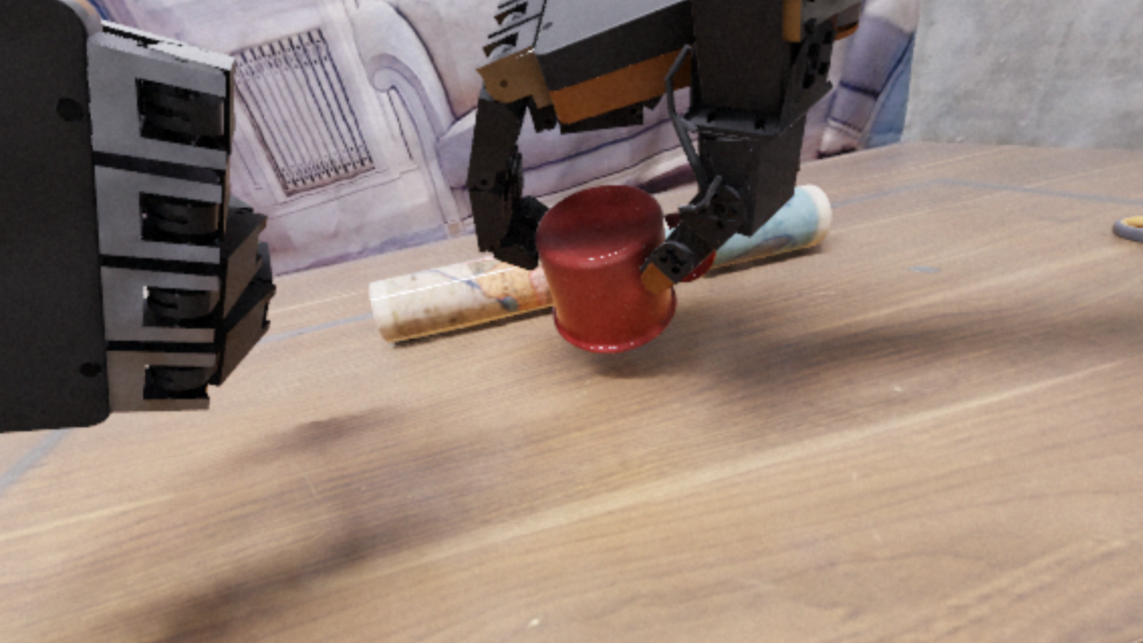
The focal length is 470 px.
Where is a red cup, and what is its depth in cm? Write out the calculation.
Pixel: (601, 301)
Edge pixels: (607, 185), (607, 352)
Apparent size = 352 - 185 = 167 px
Actual size: about 11.2 cm
Distance = focal length * actual size / apparent size = 470 * 11.2 / 167 = 31.5 cm
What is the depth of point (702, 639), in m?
0.176
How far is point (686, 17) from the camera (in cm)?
17.4
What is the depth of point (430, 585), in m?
0.215
